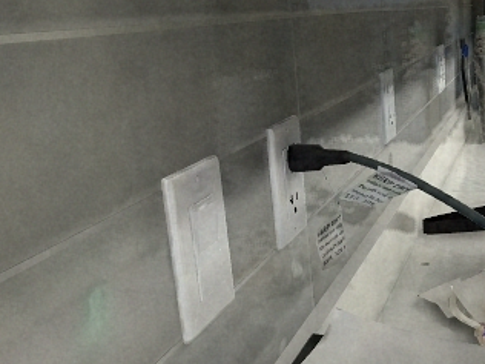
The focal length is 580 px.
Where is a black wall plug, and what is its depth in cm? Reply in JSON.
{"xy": [312, 162], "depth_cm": 51.9}
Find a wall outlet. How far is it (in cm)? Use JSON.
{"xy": [281, 189], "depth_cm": 52.4}
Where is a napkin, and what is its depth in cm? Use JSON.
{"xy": [476, 300], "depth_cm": 76.5}
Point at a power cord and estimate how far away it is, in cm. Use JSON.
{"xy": [392, 180], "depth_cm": 50.4}
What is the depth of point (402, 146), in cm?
103.4
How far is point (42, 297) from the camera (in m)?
0.277
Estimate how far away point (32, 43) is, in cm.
27.2
